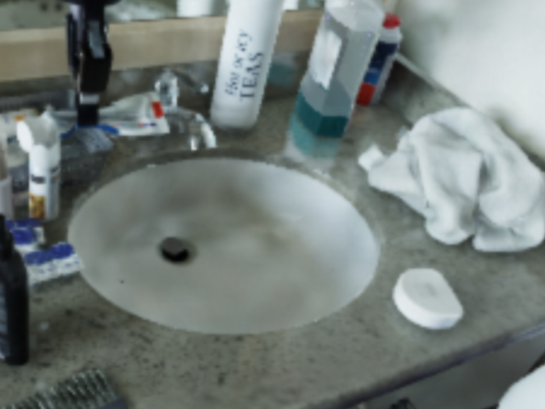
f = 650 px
Input: What depth would a depth sensor at the camera report for the tall white bottle at pixel x=255, y=15?
Output: Approximately 90.5 centimetres
Input: What's the distance to the black bottle at pixel x=8, y=323 from the camera position?
Output: Approximately 56.3 centimetres
Input: Who's farther from the camera here, the white towel at pixel x=483, y=187 or the white capped small bottle at pixel x=47, y=197?
Output: The white towel
